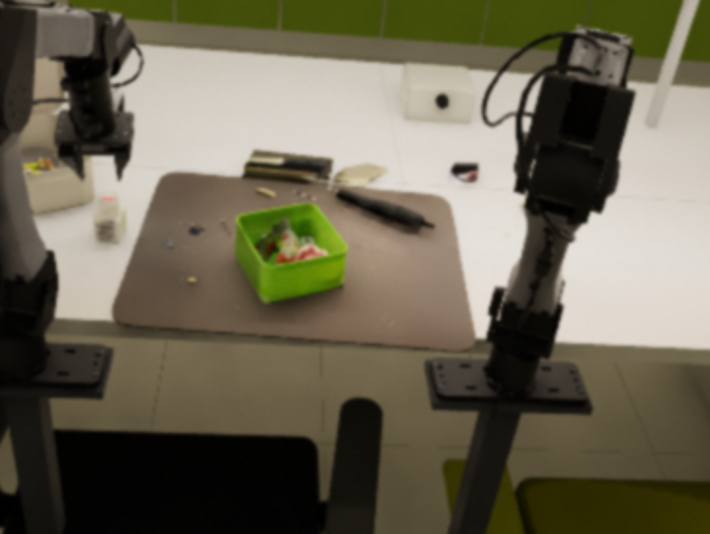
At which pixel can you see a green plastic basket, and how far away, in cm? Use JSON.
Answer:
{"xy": [303, 216], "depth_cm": 136.3}

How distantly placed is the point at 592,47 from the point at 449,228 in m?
0.524

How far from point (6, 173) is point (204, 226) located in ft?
1.643

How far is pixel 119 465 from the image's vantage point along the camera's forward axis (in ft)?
4.637

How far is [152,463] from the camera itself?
1.423m

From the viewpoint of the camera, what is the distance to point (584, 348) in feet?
4.163

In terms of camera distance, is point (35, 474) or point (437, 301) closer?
point (35, 474)

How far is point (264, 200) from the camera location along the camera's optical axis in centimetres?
146.8

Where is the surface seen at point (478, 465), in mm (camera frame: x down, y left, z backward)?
(272, -170, -1220)

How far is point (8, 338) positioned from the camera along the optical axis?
103.0 cm

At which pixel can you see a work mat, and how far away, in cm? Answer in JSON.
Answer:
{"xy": [416, 305], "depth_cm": 128.6}

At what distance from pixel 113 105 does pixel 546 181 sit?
0.617 metres

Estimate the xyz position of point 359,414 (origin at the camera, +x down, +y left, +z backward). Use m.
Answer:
(0.222, -0.008, -1.332)

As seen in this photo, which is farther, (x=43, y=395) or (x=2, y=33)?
(x=43, y=395)

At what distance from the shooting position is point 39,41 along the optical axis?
0.919 metres

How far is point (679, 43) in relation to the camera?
1.736 m

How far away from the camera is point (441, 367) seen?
115.9 cm

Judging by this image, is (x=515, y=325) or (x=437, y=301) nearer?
(x=515, y=325)
